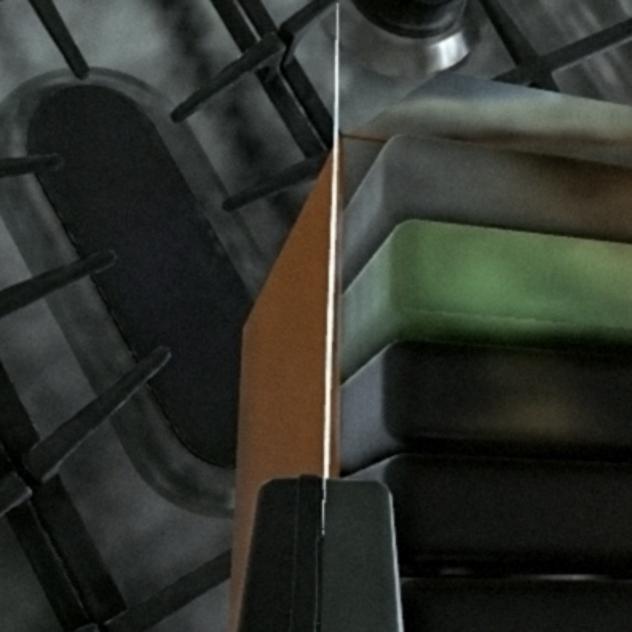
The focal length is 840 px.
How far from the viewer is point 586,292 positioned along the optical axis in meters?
0.11

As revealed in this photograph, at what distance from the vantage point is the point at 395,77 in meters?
0.55

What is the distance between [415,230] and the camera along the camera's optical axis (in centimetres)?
10.3

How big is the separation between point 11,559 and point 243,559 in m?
0.28

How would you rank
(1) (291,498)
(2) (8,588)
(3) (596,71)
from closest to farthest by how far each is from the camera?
(1) (291,498) < (2) (8,588) < (3) (596,71)

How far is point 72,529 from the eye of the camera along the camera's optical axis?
381 millimetres

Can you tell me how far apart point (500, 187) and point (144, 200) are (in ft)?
1.21

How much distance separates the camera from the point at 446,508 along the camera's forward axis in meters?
0.10

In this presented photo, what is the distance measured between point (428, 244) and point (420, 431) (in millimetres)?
23

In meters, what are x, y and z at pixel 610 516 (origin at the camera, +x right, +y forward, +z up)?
(0.036, 0.103, -0.025)

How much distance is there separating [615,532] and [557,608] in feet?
0.05

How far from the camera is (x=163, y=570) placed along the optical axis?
0.43 m

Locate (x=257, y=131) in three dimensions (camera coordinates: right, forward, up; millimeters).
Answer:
(-36, 515, 113)

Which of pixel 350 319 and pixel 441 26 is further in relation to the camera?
pixel 441 26

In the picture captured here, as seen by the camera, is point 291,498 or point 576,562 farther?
point 576,562

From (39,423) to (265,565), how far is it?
39.1cm

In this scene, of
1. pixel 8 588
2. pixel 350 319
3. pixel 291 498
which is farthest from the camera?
pixel 8 588

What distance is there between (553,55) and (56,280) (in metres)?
0.31

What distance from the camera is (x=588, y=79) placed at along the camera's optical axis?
1.939 ft

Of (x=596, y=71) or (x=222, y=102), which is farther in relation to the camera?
(x=596, y=71)

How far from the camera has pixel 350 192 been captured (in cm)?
13.7

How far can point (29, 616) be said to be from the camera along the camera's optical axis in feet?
1.34

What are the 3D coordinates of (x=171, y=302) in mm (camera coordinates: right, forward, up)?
(-76, 447, 7)
